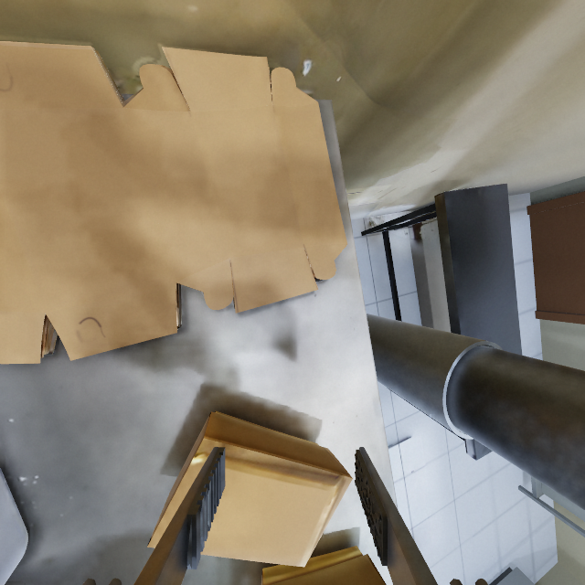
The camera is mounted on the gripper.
How far is the flattened brown cardboard boxes at (x=142, y=211) located from point (x=242, y=256)? In centimeters, please.
9
how far is point (x=174, y=558) from point (x=162, y=174) in real life
In centimeters, please.
23
Is the flattened brown cardboard boxes at (x=142, y=211) in excess of 9 cm from the lens?
yes
what is distance of point (x=198, y=335) to the camera
In centimeters, please.
21
Quick one: depth of point (x=162, y=174)? In centimeters, please.
17
Where along the depth axis is point (x=332, y=167), counting from the camera? In centimeters, please.
24
